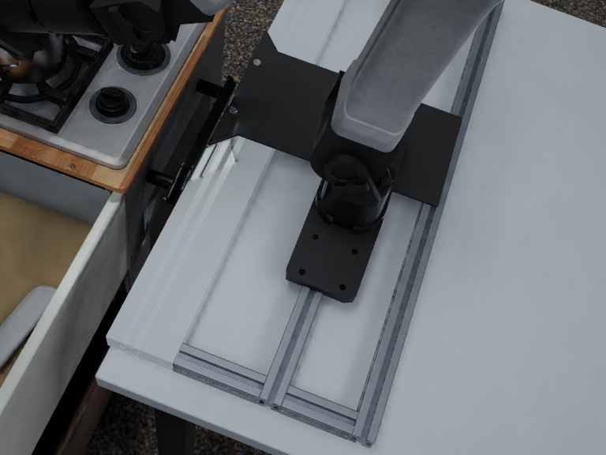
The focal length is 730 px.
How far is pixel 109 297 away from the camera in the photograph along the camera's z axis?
85.6 cm

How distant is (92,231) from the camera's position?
2.392 feet

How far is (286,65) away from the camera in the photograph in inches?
31.59

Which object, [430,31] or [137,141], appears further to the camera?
[137,141]

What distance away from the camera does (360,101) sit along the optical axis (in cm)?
55.2

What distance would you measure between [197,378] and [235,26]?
1.115m

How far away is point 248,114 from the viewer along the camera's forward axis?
76.2 cm

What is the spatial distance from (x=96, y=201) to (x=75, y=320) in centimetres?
12.8

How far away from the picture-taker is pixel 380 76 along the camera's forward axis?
528 millimetres

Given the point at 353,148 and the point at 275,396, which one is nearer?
the point at 353,148

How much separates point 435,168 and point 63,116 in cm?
38.9

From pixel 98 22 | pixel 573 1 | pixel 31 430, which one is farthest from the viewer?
pixel 573 1

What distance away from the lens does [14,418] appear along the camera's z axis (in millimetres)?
674

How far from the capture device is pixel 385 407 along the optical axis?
634 mm

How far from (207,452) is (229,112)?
2.015 ft

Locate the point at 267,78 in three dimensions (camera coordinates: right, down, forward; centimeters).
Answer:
(-3.8, -16.1, 78.9)

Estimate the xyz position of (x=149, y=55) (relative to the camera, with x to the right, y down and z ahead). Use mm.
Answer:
(-170, -190, 804)
